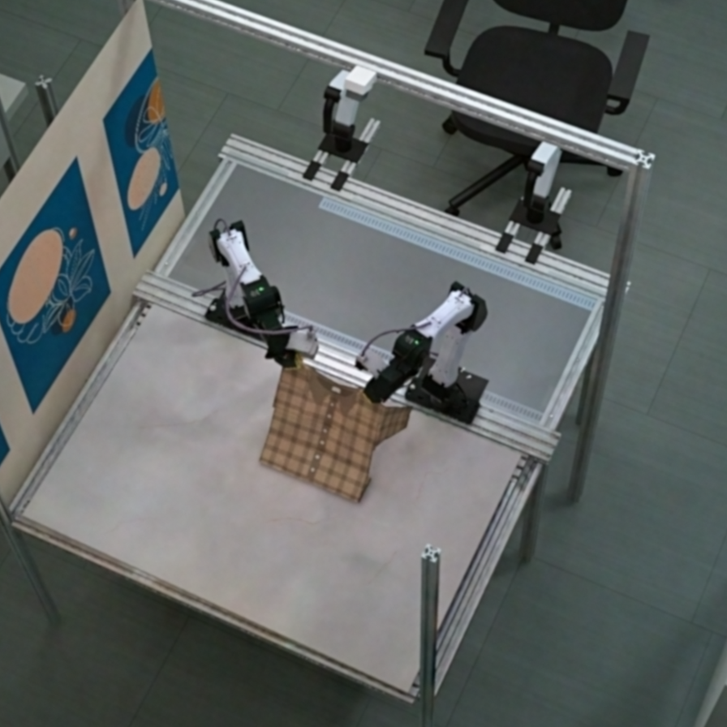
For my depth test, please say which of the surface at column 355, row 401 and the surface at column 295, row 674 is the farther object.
The more distant is the surface at column 295, row 674.
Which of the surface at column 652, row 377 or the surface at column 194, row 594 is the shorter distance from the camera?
The surface at column 194, row 594.
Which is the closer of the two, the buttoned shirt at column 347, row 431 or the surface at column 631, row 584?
That's the buttoned shirt at column 347, row 431.
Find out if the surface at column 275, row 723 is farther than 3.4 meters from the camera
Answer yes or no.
yes
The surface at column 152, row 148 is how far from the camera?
It's about 4.58 meters away.
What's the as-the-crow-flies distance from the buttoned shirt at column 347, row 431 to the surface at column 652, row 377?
Close to 1.45 meters.
